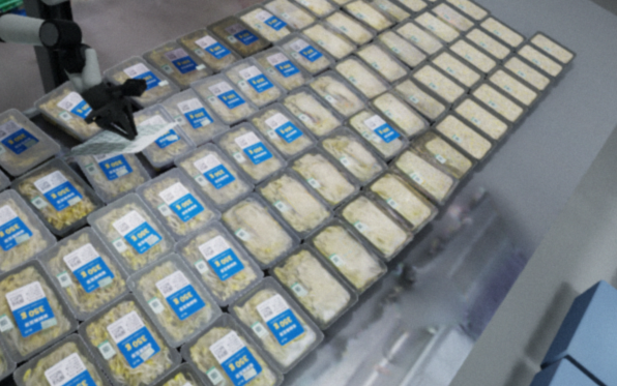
1. How far is the point at (557, 176) to the sprout box at (327, 179)? Round it. Spell it out.
Seventy-nine centimetres.
2. How far does the point at (499, 269) sit from the point at (464, 275)? Round it. Spell it out.
Eleven centimetres.
3. Which is farther away in this picture, the point at (558, 28) or the sprout box at (327, 179)?
The point at (558, 28).
4. Next: the point at (5, 25) or the point at (500, 179), which is closer to the camera?
The point at (5, 25).
